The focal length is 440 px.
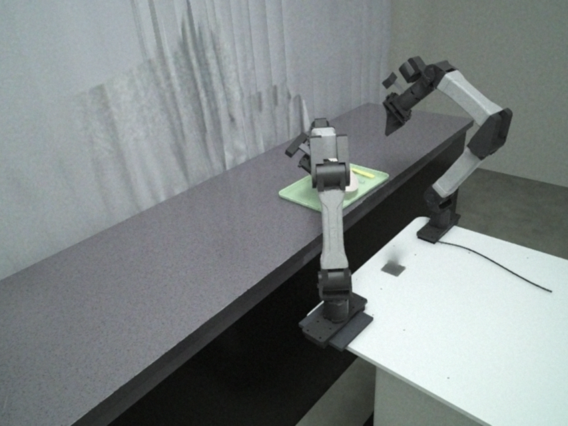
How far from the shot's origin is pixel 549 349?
103.9cm

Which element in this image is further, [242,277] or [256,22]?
[256,22]

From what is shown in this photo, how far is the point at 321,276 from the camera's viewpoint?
42.93 inches

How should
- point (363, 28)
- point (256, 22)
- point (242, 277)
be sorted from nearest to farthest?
point (242, 277), point (256, 22), point (363, 28)

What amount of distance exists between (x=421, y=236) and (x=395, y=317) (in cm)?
38.6

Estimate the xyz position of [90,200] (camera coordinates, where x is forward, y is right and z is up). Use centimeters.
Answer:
(144.8, -63.2, 4.3)

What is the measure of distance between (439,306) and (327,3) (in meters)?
1.546

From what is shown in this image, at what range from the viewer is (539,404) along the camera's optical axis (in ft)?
3.011

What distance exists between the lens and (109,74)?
137.8 centimetres

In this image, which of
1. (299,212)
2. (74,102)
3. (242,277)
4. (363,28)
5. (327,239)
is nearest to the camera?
(327,239)

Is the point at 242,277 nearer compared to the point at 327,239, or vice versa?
the point at 327,239

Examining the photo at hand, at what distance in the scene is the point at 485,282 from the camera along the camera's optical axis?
1.264 metres

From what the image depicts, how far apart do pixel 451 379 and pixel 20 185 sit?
1255 mm

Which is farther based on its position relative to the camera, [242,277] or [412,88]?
[412,88]

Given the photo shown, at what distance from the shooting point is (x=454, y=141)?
7.040ft

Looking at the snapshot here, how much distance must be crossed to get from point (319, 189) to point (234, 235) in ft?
1.517

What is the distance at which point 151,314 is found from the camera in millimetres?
1109

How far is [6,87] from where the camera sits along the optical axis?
117.5cm

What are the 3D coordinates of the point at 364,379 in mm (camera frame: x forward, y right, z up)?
(1897, 347, -719)

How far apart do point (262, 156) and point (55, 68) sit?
2.991 feet

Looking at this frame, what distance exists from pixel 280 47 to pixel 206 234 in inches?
38.01

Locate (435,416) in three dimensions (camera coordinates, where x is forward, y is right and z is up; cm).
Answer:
(119.5, 41.1, -55.3)

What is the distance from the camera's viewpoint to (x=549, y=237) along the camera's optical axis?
2705 millimetres
